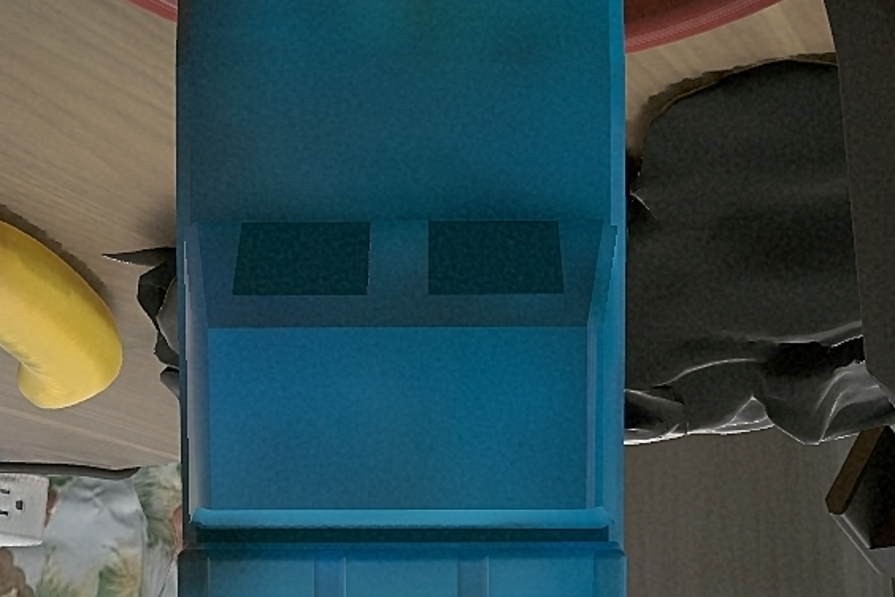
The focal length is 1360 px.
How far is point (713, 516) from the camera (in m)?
1.87
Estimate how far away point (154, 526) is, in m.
1.04
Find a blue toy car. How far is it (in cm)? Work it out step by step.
Pixel: (453, 151)
Endpoints: (179, 361), (625, 361)
Apparent size = 625 - 179 = 446 px
True size ~ 3.0 cm
Depth = focal length * true size / apparent size = 1360 * 3.0 / 446 = 9.1 cm
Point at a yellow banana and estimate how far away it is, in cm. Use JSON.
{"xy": [78, 334], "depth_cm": 46.6}
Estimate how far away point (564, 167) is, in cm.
9.5
